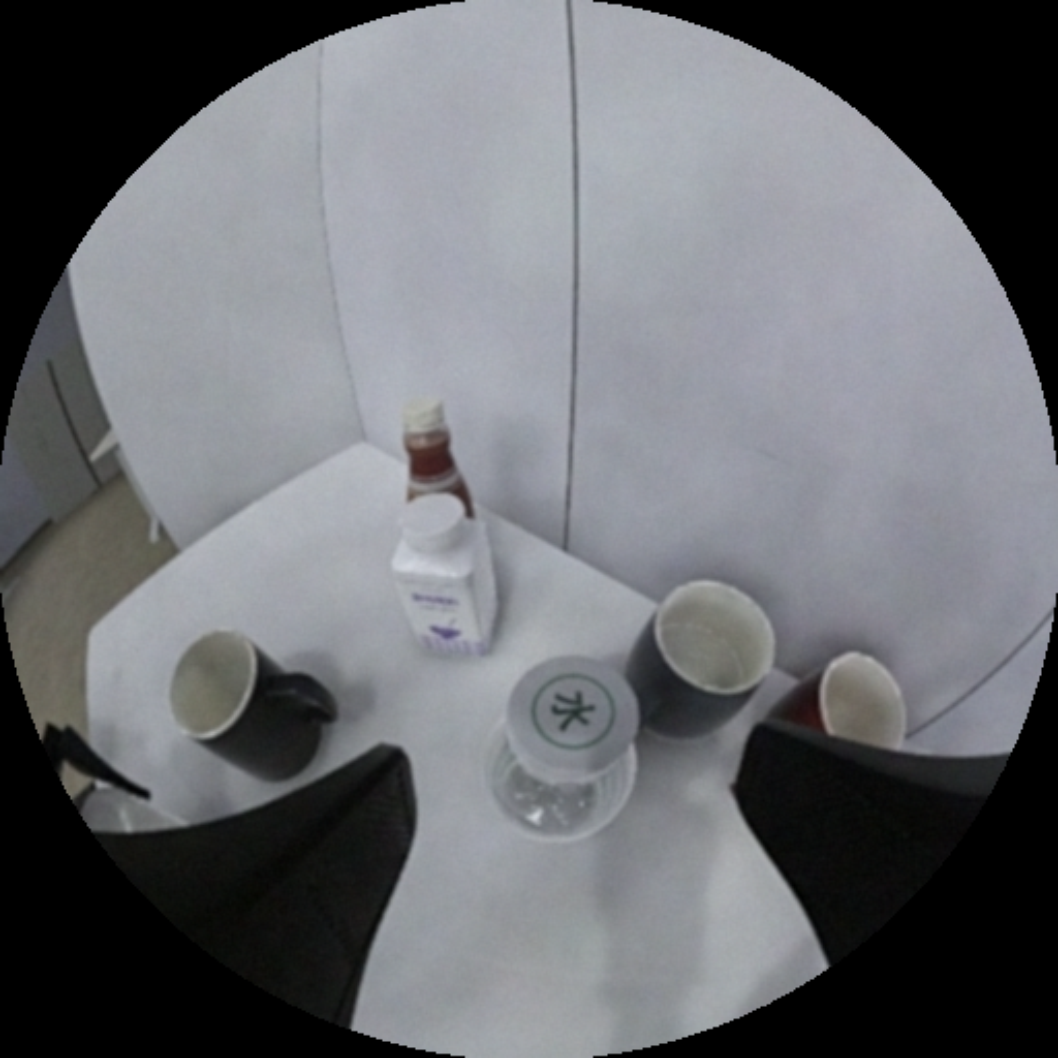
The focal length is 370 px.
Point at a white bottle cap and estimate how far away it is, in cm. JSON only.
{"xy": [439, 527], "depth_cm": 20.5}
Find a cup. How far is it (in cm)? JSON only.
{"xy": [273, 736], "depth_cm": 16.4}
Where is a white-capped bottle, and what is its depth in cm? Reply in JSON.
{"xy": [426, 416], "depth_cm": 23.8}
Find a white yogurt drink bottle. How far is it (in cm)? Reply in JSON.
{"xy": [439, 581], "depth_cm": 21.8}
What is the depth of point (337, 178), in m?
0.261
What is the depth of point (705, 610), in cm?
23.7
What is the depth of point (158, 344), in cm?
26.7
